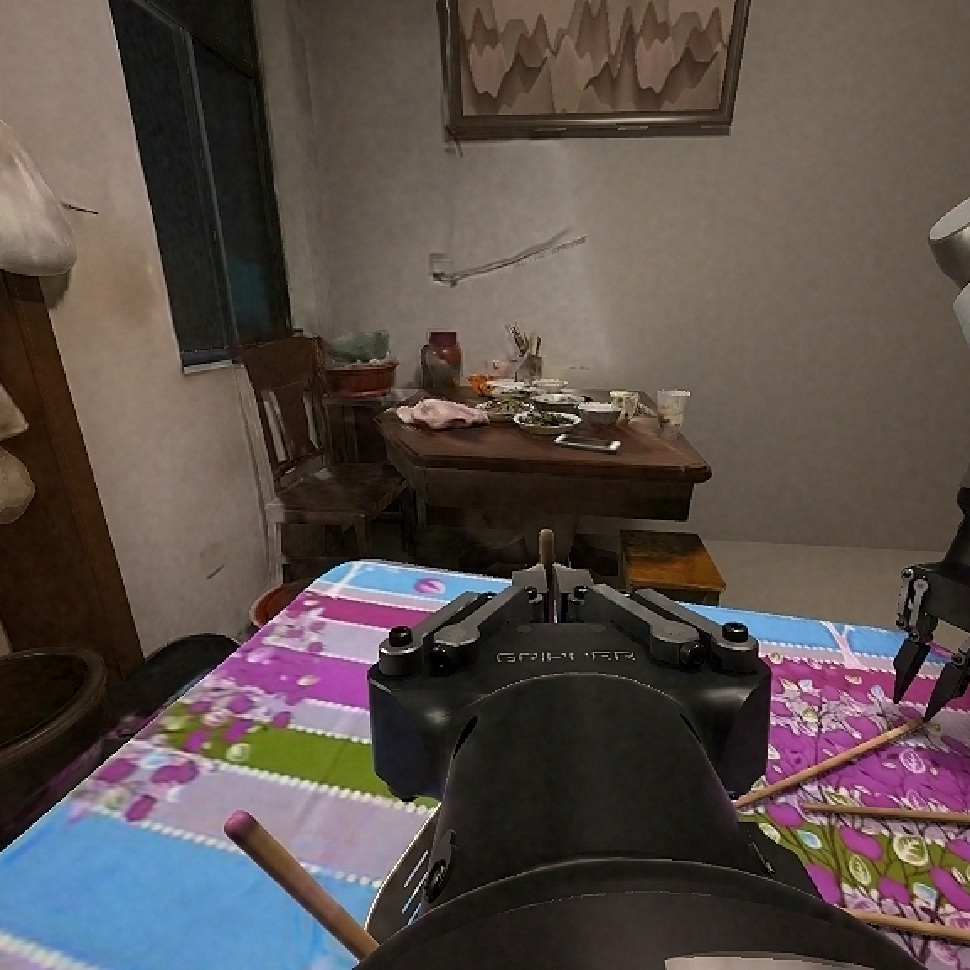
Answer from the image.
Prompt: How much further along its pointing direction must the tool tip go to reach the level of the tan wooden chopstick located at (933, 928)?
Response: Looks like 1.8 inches.

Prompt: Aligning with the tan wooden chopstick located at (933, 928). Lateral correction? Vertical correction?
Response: Correction is 9.4 inches to the right and 9.5 inches down.

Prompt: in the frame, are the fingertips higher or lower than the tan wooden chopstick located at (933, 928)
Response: The fingertips are higher in the frame.

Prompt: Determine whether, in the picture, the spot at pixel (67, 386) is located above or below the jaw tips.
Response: In the picture, the spot at pixel (67, 386) is above the jaw tips.

